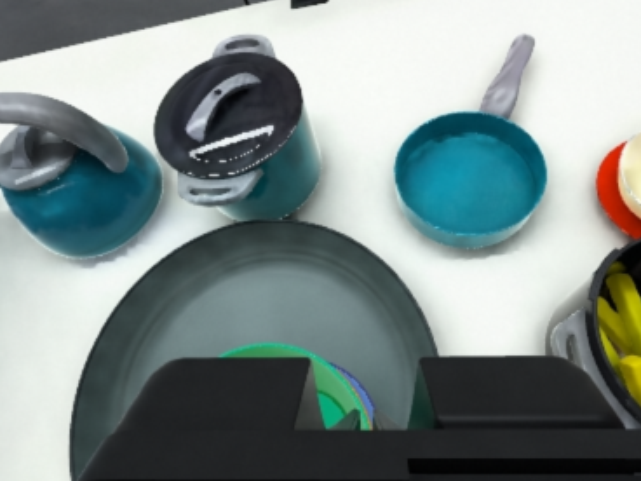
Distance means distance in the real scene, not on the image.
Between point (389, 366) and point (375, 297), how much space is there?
0.167 ft

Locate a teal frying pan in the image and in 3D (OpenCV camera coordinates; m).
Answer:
(462, 161), at (0.121, -0.067, 0.326)

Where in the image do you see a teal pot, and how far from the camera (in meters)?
(274,176), 0.289 meters

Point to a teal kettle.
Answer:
[82,216]

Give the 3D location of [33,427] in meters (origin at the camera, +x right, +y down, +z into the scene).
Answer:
(-0.220, 0.146, 0.320)

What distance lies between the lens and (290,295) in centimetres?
30.9

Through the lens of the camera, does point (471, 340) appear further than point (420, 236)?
No

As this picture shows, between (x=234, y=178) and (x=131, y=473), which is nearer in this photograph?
(x=131, y=473)

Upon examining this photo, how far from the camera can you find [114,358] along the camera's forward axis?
30.5 cm

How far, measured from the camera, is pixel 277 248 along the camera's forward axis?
0.320 m

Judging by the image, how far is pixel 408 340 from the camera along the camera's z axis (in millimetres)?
269

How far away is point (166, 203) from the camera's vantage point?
37.9 centimetres

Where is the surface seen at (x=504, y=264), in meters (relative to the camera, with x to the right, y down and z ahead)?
(0.140, 0.018, 0.287)

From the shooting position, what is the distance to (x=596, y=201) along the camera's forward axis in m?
0.290

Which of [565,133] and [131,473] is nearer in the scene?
[131,473]

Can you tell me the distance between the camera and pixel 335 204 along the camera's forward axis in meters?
0.339

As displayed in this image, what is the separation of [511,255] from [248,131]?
21.3cm

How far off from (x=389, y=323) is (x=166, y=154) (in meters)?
0.199

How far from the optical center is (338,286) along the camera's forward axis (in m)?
0.303

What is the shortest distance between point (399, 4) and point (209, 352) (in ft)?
1.285
